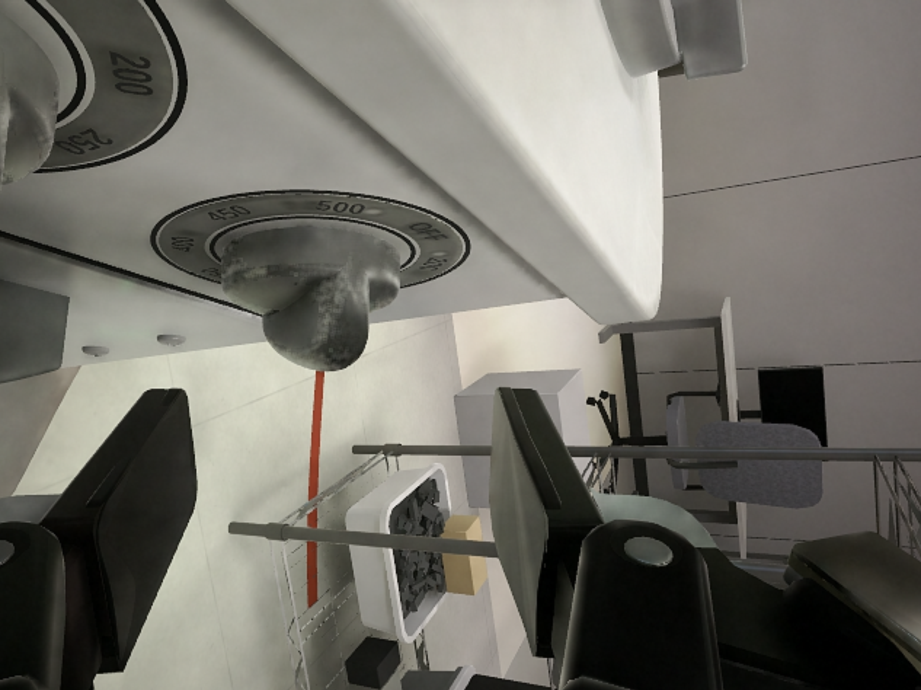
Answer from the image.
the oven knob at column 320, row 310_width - 3.1 centimetres.
